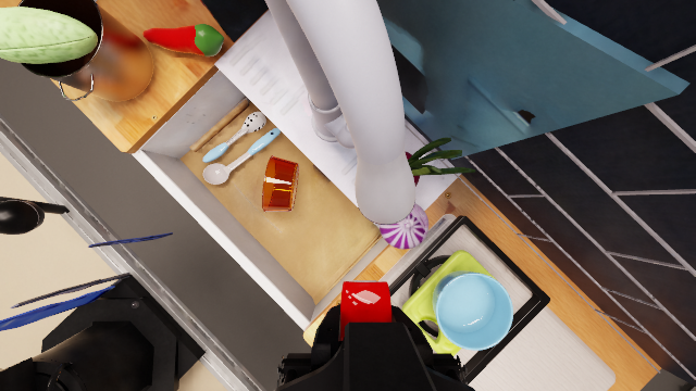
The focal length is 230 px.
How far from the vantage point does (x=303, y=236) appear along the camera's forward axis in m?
0.375

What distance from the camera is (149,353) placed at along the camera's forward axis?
0.264 meters

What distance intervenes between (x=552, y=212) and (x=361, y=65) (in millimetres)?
244

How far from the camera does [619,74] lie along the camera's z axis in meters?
0.094

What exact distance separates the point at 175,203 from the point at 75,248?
850 mm

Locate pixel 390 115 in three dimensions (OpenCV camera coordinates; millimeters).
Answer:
(14, -26, 73)

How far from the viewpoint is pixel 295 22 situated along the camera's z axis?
111 millimetres

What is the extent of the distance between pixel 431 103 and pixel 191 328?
38.4cm

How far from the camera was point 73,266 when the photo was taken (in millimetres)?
311

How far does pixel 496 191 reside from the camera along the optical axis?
25.9 cm

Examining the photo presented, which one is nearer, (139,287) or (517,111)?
(517,111)

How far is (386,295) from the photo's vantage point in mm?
160

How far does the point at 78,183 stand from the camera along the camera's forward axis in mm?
1057

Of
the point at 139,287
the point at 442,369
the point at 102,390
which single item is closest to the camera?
the point at 442,369

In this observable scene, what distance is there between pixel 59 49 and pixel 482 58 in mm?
369

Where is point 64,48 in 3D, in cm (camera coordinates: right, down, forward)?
(-27.1, -14.1, 21.7)
